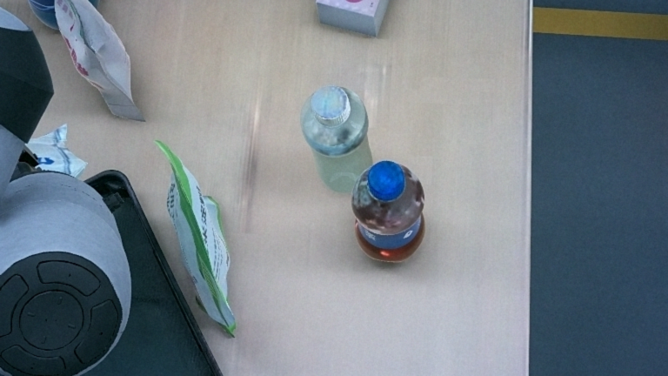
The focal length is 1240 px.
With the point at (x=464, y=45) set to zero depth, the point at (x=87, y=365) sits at -587 millimeters.
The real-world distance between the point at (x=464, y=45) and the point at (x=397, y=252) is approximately 237 millimeters.
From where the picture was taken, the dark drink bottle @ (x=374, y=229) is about 1053 millimeters away.
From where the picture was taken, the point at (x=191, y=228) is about 1016 millimeters away.
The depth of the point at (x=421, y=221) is 1116 millimeters.
